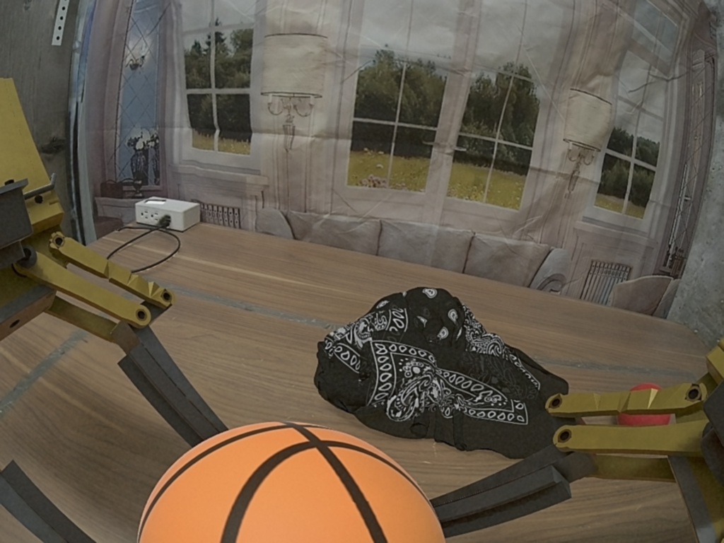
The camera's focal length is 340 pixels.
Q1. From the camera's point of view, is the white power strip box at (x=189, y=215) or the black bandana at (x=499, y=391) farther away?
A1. the white power strip box

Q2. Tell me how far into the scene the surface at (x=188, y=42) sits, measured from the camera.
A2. 19.7 inches

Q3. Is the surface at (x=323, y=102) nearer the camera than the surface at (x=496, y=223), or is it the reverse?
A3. the surface at (x=323, y=102)

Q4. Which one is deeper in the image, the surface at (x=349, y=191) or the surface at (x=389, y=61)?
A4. the surface at (x=349, y=191)

